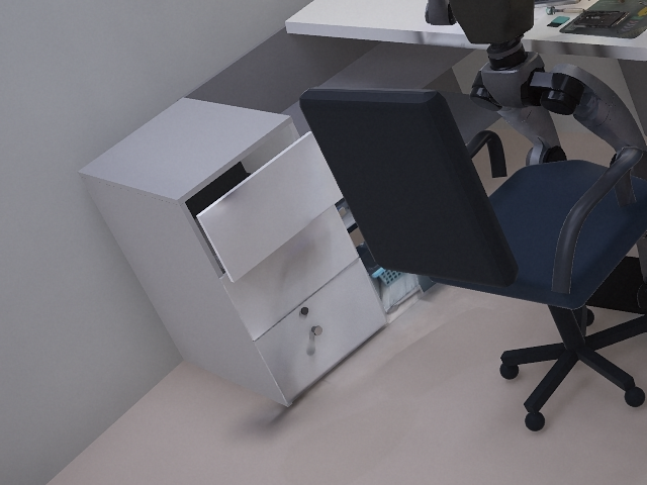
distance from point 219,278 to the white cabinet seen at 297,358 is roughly 0.35 meters
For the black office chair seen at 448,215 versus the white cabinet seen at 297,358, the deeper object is the white cabinet.
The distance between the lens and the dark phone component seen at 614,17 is 3.68 meters.
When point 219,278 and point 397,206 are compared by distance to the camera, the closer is point 397,206.
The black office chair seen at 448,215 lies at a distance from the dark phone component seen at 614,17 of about 0.75 meters.
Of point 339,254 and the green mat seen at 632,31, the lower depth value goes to the green mat seen at 632,31.
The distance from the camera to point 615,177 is 3.34 meters.
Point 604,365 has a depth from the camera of 3.63 meters.
